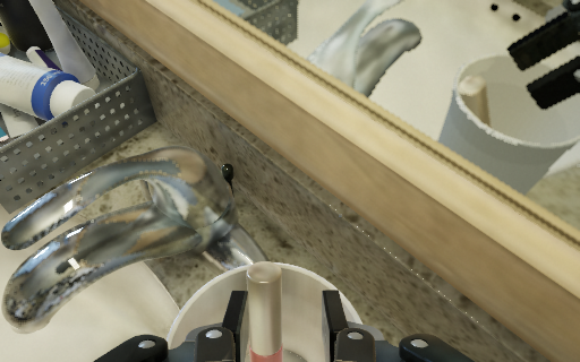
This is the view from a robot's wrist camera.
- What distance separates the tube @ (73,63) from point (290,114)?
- About 264 mm.
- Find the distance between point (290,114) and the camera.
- It's 265 mm away.
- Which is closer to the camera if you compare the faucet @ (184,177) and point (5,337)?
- Going with the faucet @ (184,177).
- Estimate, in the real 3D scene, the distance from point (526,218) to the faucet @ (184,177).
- Close to 187 mm.
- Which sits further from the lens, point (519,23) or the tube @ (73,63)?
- The tube @ (73,63), I'd say.
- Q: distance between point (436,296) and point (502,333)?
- Looks like 37 mm.
